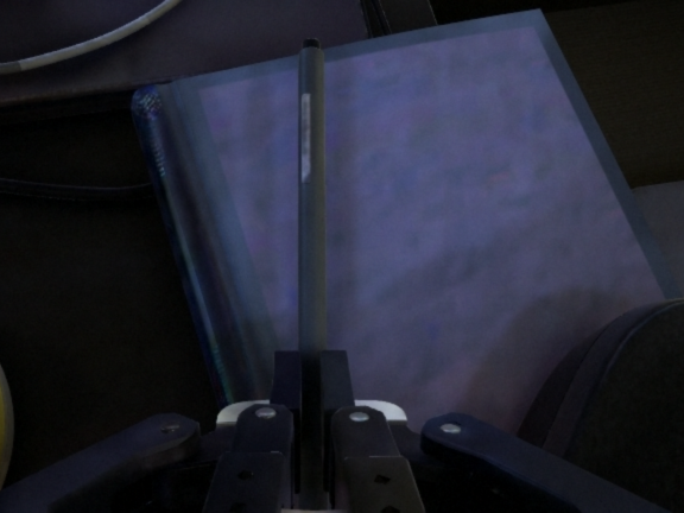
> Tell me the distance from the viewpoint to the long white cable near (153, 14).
The camera is separated from the long white cable near (153, 14) by 29.3 cm.
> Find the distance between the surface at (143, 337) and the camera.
Looking through the camera, the surface at (143, 337) is about 26.7 cm away.
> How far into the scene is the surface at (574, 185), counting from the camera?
Along the camera's viewing axis, the surface at (574, 185) is 26.7 cm out.
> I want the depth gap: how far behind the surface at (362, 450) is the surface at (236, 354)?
The depth gap between the surface at (362, 450) and the farther surface at (236, 354) is 8.7 cm.
